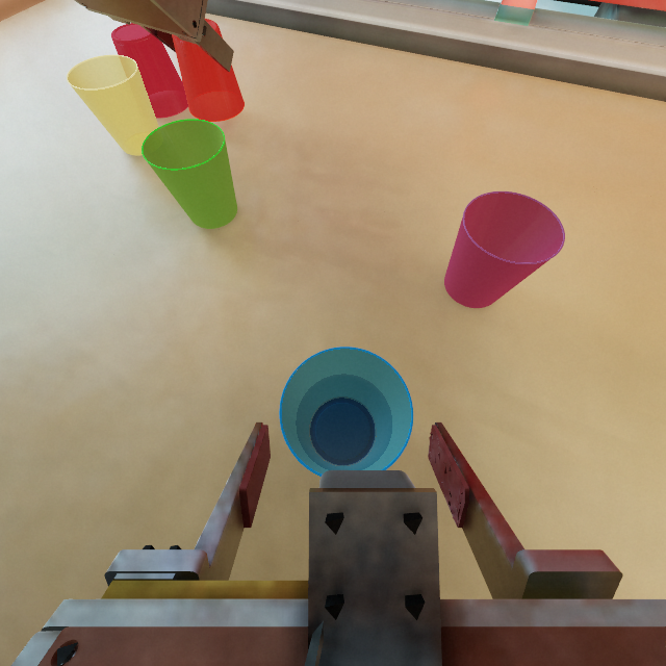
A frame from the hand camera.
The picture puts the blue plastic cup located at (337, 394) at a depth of 8 inches.
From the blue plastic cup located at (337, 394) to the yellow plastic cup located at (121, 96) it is 16 inches.
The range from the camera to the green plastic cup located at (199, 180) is 11 inches.
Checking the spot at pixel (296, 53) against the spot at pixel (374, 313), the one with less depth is the spot at pixel (374, 313).
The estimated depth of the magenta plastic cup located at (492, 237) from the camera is 11 inches.
